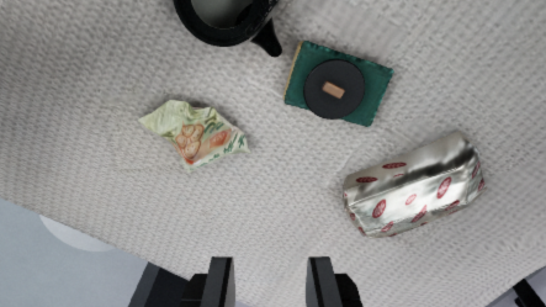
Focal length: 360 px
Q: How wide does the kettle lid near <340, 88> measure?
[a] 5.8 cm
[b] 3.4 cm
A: [a] 5.8 cm
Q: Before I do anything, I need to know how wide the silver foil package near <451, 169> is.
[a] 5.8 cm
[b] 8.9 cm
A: [b] 8.9 cm
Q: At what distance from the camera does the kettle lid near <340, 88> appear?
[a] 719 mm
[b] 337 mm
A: [b] 337 mm
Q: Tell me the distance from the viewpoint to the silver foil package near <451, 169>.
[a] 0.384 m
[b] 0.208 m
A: [a] 0.384 m
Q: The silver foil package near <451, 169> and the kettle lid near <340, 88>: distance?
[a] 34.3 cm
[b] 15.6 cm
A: [b] 15.6 cm
